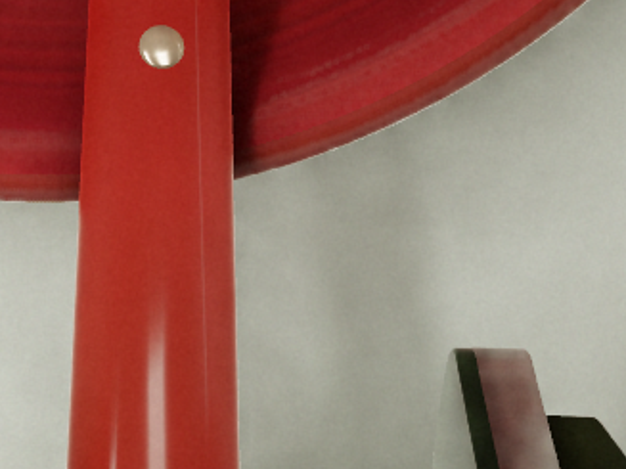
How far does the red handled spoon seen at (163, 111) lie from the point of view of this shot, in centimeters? 15.6cm
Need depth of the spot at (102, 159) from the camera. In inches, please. 6.1in
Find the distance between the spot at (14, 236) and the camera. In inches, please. 9.0in
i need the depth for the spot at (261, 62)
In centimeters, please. 17.2cm
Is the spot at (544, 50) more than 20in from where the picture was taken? No
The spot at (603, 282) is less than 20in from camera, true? Yes
